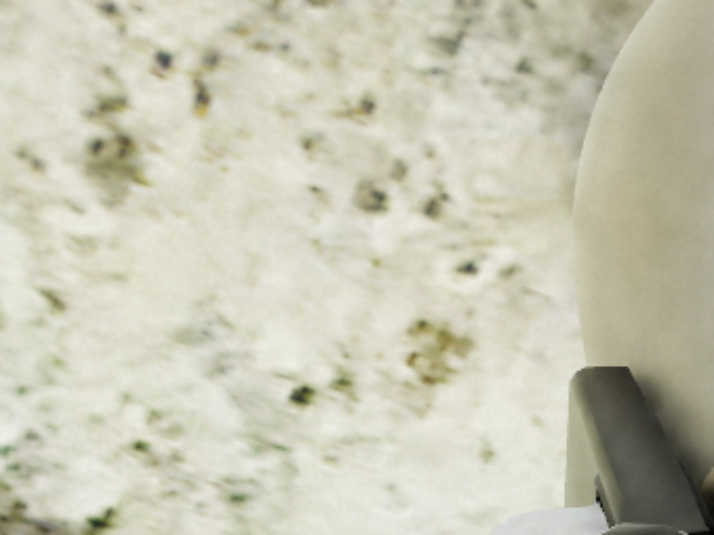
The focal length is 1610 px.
Question: Is point (20,234) more distant from the camera than 60 cm?
Answer: No.

Question: How far away from the viewer does point (483,106) sit? I need it in centimetres. No need to be exact.
Answer: 25 cm.

Question: Depth reading at point (144,150)? I need it in centimetres. No need to be exact.
Answer: 25 cm.

Question: For the log: distance between point (483,106) and point (487,276)? I need it in centimetres. No need to be exact.
Answer: 3 cm.

Question: What distance is point (283,283) from the camera at? I need it in centimetres. No need to be exact.
Answer: 26 cm.

